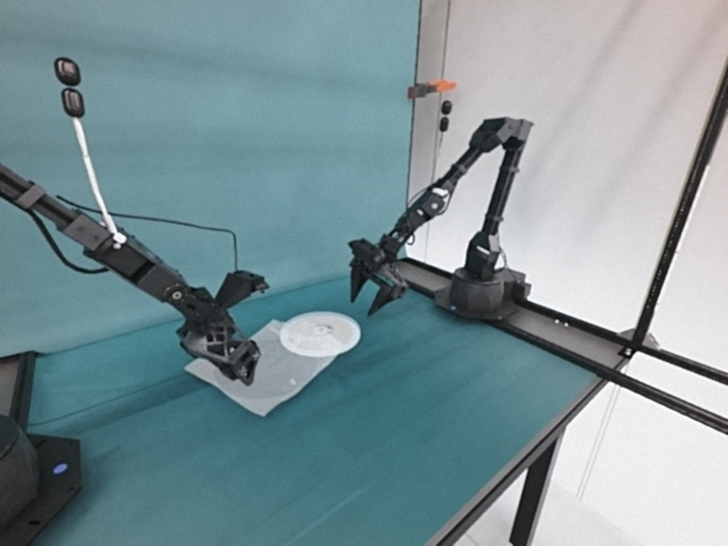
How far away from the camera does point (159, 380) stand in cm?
62.8

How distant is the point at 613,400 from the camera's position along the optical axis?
1.044 m

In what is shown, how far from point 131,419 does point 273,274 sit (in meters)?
0.498

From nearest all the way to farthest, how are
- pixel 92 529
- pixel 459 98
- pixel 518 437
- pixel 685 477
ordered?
1. pixel 92 529
2. pixel 518 437
3. pixel 685 477
4. pixel 459 98

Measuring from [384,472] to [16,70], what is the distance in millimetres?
860

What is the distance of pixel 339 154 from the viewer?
100.2 centimetres

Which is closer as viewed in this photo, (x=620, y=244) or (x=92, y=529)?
(x=92, y=529)

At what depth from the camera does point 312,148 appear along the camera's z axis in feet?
3.101

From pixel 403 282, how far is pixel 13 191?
2.132 ft

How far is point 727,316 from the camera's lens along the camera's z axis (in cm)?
81.3

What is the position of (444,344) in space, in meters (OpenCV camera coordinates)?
(0.177, 0.158, 0.766)

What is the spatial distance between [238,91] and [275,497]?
80.0 centimetres

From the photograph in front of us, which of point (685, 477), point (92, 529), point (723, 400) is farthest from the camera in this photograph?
point (685, 477)

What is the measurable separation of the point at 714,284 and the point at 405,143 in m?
0.890

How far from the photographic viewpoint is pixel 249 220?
0.896 metres

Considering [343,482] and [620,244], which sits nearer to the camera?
[343,482]

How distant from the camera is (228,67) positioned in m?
0.765

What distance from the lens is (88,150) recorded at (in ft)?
2.163

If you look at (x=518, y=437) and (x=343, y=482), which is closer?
(x=343, y=482)

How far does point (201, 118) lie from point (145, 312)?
1.483 ft

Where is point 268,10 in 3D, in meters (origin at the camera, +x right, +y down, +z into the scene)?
(-0.215, -0.590, 0.782)

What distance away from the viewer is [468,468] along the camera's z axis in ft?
1.558

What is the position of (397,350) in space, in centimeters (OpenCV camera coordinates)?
(7.2, 16.5, 74.0)
